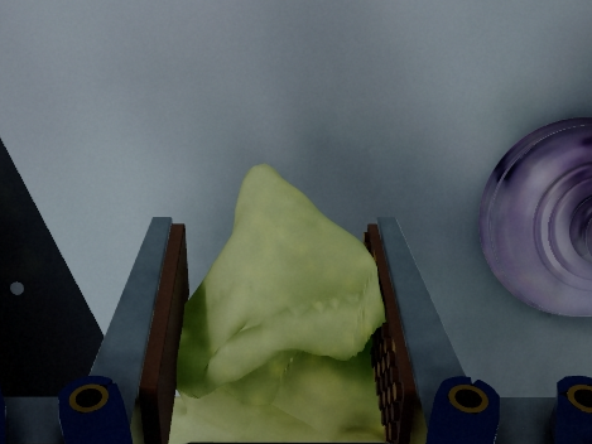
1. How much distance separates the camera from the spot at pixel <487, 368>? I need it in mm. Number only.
308
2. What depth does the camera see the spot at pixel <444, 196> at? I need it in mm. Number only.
296
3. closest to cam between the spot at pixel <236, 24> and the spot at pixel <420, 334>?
spot at pixel <420, 334>
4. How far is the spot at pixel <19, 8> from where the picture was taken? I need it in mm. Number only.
279
